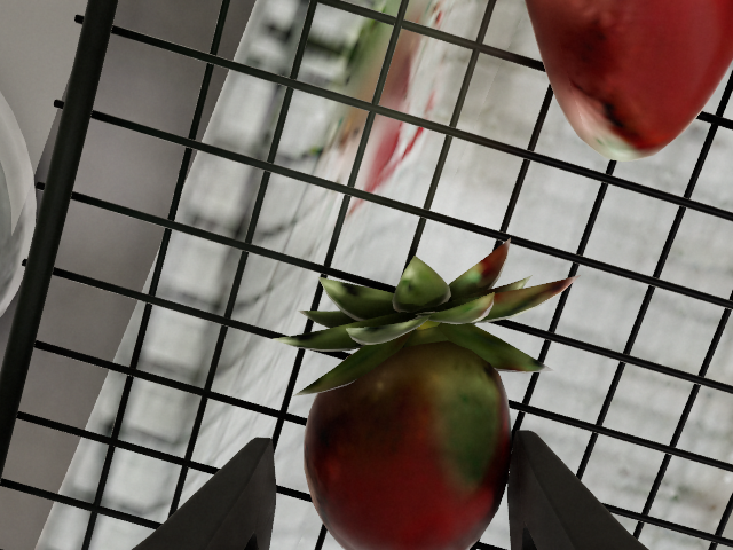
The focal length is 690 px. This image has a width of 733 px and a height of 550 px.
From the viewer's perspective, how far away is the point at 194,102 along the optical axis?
7.30 inches

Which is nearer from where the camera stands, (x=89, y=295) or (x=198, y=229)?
(x=198, y=229)

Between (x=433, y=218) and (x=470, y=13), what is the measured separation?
7.4 centimetres

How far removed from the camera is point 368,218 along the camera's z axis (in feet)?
0.553

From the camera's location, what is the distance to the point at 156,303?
12.0 centimetres

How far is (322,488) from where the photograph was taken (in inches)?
4.06

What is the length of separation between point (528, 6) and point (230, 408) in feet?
0.303

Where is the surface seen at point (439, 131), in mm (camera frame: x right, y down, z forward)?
(12, -23, 113)

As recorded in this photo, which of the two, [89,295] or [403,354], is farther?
[89,295]

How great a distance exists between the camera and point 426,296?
0.096 meters

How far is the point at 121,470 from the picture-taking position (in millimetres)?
129

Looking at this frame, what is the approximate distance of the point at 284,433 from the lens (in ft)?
0.585

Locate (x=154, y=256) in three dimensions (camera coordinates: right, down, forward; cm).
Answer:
(-5.8, -0.5, 19.3)

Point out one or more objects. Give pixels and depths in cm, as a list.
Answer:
- black wire rack (60, 164): 11.1 cm

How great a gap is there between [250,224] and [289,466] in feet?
0.301

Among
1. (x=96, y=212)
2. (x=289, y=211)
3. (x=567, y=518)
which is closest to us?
(x=567, y=518)

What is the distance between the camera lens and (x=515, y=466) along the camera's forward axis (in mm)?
108

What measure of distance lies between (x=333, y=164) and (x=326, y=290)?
4.2 cm
